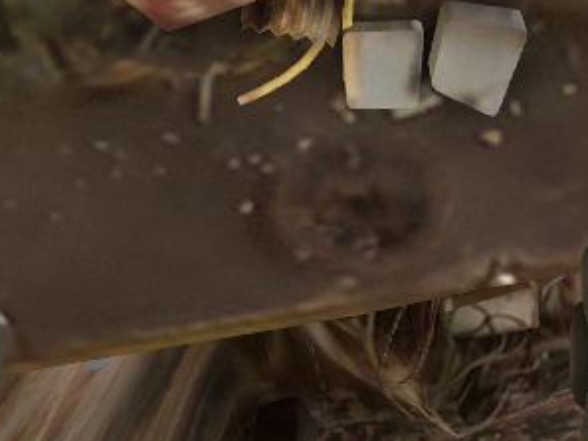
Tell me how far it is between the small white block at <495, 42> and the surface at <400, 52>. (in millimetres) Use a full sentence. In the real scene, the small white block at <495, 42> and the surface at <400, 52> are separated by 21 millimeters, point to point.
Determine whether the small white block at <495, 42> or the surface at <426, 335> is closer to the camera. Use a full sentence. Comparing the small white block at <495, 42> and the surface at <426, 335>, the smaller distance from the camera belongs to the small white block at <495, 42>.
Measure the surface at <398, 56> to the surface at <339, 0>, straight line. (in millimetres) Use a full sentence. The surface at <339, 0> lies at a distance from the surface at <398, 56> of about 22 millimeters.
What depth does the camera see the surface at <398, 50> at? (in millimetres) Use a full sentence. The photo places the surface at <398, 50> at a depth of 291 millimeters.
